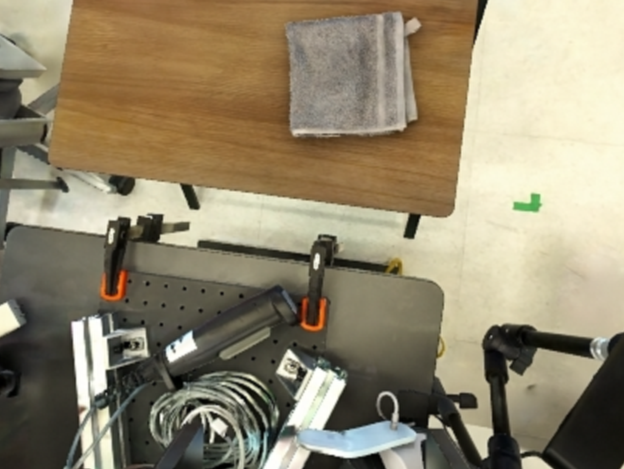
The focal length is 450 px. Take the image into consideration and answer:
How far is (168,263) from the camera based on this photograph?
0.611 meters

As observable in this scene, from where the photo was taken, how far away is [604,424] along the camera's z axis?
0.863 ft

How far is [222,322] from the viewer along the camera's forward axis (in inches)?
21.59

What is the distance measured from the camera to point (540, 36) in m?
1.264

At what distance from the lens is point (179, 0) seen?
667 millimetres

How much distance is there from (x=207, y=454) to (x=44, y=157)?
1078 millimetres

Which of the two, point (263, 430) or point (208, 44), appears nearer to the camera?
point (263, 430)

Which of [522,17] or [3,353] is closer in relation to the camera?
[3,353]

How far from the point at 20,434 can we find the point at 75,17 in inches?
24.25

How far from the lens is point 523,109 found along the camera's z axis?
4.205 ft

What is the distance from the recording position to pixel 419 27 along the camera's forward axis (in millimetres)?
606

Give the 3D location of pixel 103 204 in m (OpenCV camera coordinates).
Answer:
(-0.670, -0.103, 1.448)

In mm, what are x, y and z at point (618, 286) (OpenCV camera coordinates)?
(868, 142, 1280)

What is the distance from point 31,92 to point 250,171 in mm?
1216

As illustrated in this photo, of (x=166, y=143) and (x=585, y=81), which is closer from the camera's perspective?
(x=166, y=143)

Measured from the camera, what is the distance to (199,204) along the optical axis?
4.630 feet

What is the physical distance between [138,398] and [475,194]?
1.049m
